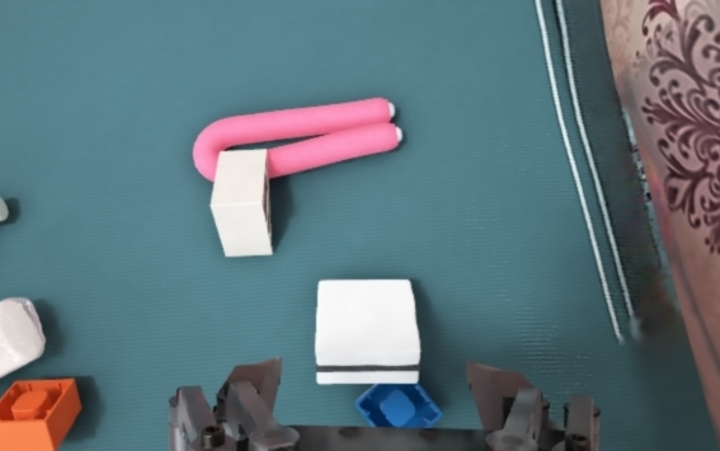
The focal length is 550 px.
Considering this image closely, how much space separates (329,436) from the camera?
13.6cm

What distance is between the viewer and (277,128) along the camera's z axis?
1.064 feet

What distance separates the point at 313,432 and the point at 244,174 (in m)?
0.191

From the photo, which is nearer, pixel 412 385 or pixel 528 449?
pixel 528 449

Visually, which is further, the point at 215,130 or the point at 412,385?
the point at 215,130

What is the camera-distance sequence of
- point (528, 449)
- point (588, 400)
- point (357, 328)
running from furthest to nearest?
point (357, 328) → point (588, 400) → point (528, 449)

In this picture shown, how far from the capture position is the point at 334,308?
282 millimetres

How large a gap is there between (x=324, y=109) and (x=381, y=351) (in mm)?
147

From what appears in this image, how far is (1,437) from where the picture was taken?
0.870ft

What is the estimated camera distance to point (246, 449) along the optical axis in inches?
5.03

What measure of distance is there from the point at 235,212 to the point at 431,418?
147mm

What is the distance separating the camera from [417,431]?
0.140m

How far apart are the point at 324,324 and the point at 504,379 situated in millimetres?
109

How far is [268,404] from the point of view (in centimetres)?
19.0

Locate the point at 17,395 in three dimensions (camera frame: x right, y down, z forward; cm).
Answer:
(-18.3, 9.1, 29.0)

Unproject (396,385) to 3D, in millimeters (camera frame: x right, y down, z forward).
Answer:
(20, 86, 299)

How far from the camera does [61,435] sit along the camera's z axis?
0.908ft
